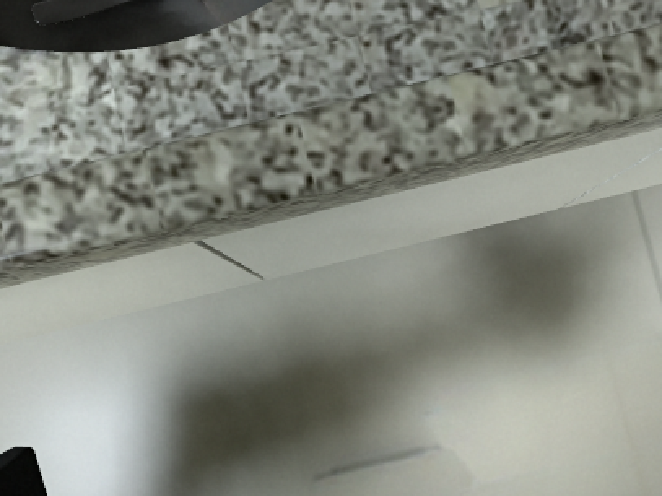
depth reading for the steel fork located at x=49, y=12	39.8 centimetres
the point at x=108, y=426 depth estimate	103.7 centimetres
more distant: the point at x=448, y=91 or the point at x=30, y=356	The point at x=30, y=356
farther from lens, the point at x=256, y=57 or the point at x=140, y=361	The point at x=140, y=361
